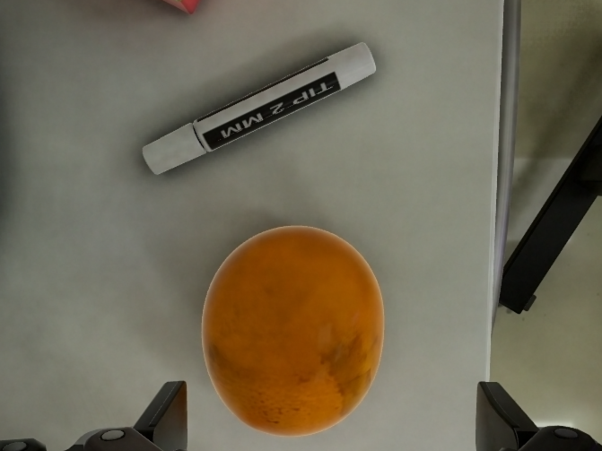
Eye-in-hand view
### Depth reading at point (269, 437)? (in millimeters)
302

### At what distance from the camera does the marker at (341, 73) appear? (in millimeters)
269

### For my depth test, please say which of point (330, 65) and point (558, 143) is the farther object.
point (558, 143)

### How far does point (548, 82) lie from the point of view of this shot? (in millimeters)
1116

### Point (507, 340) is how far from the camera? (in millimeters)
1160

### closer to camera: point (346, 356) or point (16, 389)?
point (346, 356)

